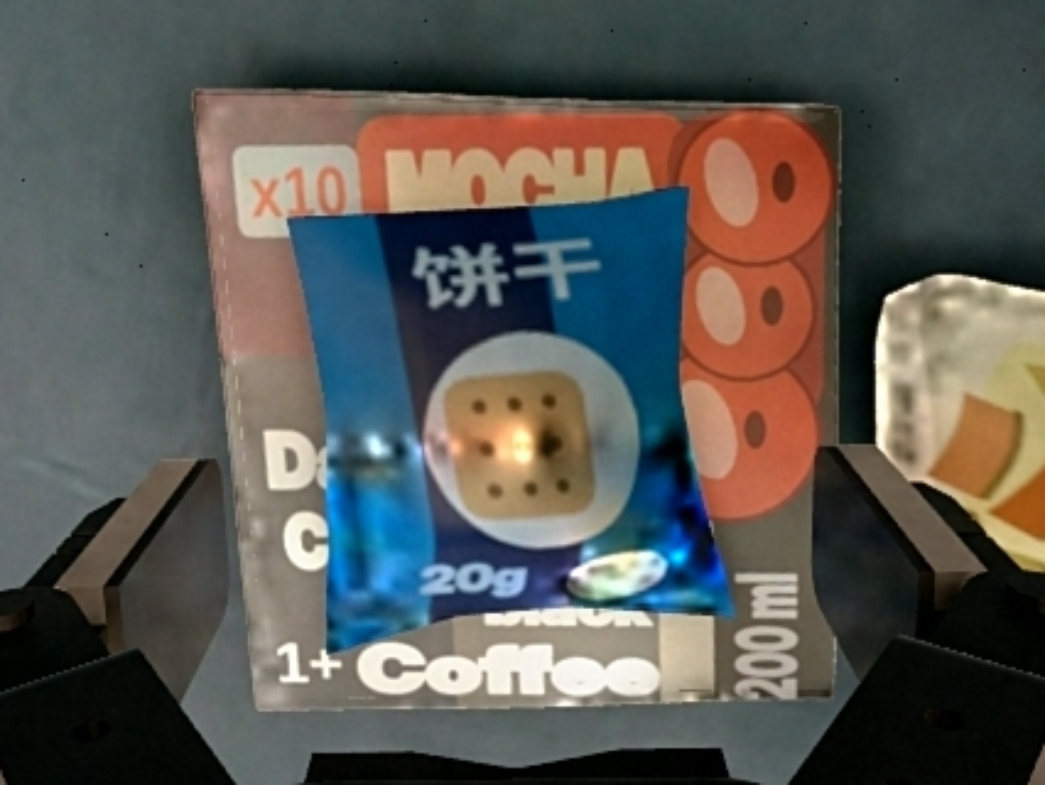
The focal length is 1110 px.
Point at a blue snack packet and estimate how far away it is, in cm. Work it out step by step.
Location: (447, 428)
Opposite edges: (491, 209), (528, 610)
Size in pixels = √((528 − 491)² + (610 − 209)²) = 403 px
Real size ≈ 7.4 cm
Distance from the camera = focal length × real size / size in pixels = 1110 × 7.4 / 403 = 20.4 cm
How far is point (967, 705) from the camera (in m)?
0.076
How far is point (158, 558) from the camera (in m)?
0.121
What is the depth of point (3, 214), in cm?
22.6
